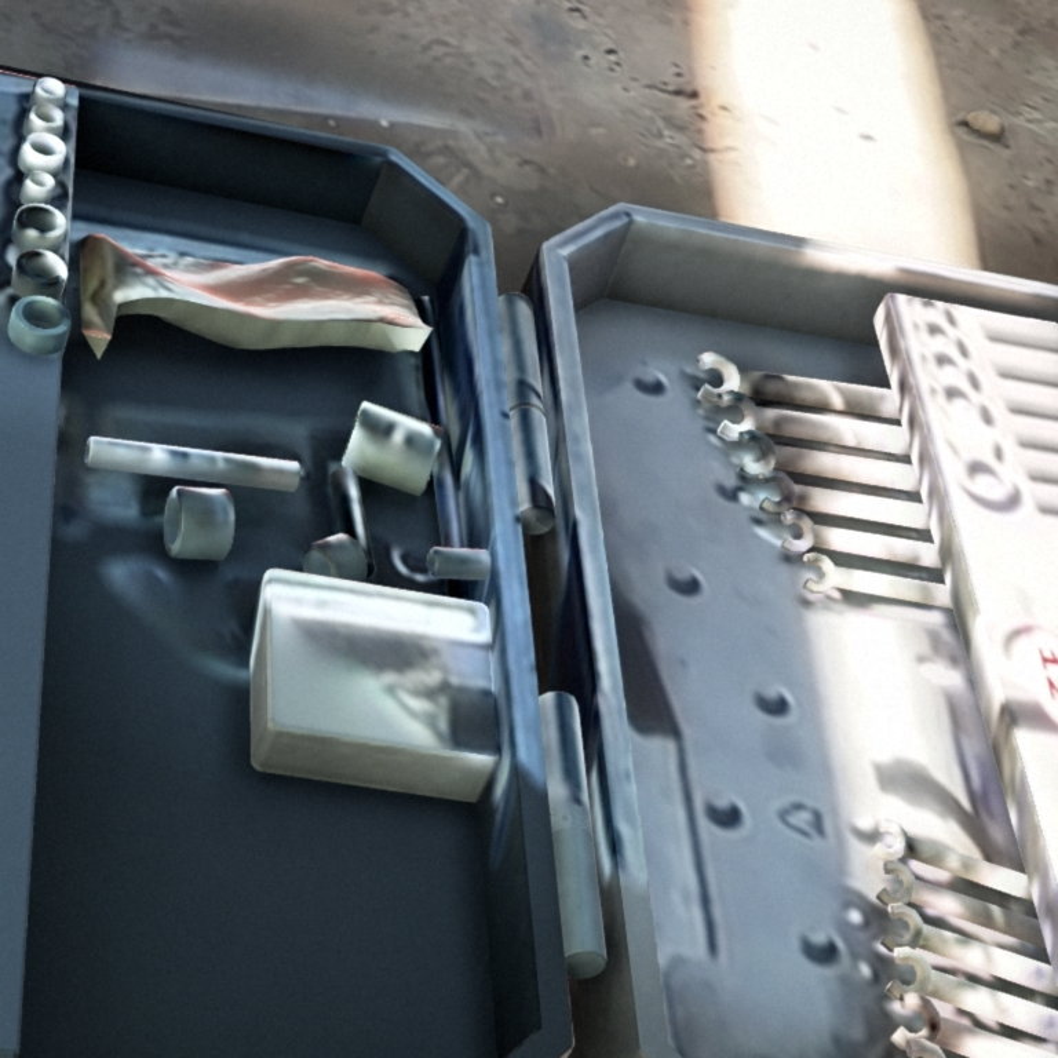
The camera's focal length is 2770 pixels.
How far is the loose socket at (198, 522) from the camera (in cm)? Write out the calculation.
Physical span: about 2.4 cm
Opposite edges: (197, 559), (200, 487)
Apparent span = sqrt((200 - 197)^2 + (559 - 487)^2) = 72 px
Distance from the camera = focal length * physical span / apparent span = 2770 * 2.4 / 72 = 92.3 cm
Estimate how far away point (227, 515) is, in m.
0.923
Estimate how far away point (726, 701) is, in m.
0.986
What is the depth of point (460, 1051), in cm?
83.1
